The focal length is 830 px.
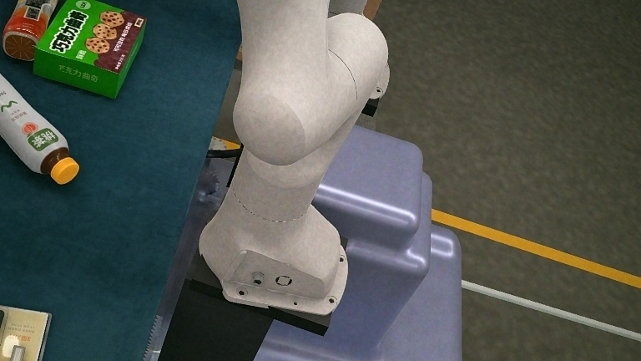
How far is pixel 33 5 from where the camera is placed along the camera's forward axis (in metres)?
1.365

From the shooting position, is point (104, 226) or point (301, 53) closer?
point (301, 53)

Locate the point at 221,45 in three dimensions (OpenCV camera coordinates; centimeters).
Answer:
(-18.3, -24.9, 153.9)

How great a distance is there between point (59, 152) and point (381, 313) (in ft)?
2.079

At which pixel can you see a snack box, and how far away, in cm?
[78,56], 132.2 cm

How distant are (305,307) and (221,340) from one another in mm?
172

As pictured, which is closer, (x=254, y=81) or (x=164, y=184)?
(x=254, y=81)

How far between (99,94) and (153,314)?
423 millimetres

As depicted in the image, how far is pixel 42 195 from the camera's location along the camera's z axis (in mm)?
1192

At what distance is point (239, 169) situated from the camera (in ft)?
3.536

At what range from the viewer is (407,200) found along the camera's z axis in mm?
1377

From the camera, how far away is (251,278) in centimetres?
115.6

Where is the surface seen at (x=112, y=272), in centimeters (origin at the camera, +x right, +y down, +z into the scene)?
(-28.6, 12.7, 114.4)

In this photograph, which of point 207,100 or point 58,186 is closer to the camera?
point 58,186

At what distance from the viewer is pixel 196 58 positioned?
149.2 centimetres

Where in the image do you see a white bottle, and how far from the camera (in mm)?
(38,157), 1176 mm

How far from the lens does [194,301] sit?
1.211 metres

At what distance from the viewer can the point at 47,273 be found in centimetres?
111.2

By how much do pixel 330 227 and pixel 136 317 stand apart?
0.296m
